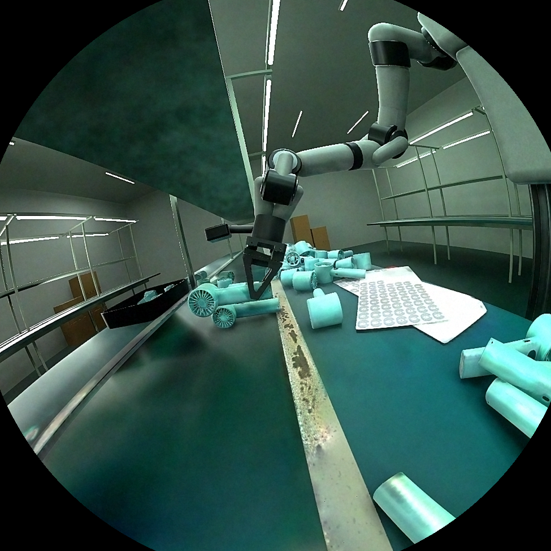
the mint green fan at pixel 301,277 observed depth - 548 millimetres
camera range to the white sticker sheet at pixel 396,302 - 345 millimetres
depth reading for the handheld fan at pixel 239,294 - 358 millimetres
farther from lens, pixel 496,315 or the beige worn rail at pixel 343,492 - pixel 496,315
